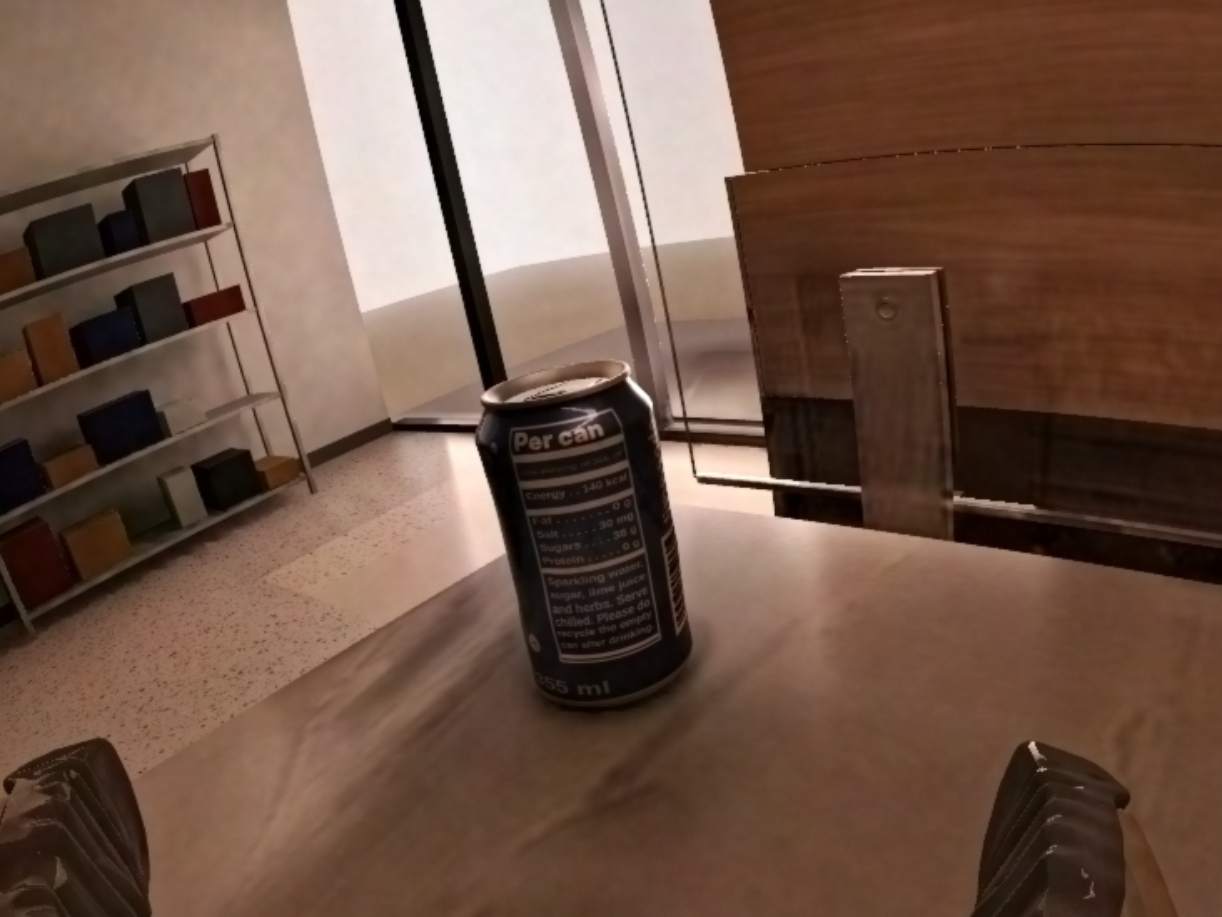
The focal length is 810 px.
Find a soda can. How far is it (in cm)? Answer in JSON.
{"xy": [633, 640], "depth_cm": 29.3}
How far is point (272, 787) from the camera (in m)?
0.300
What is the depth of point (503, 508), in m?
0.283
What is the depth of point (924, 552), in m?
0.365
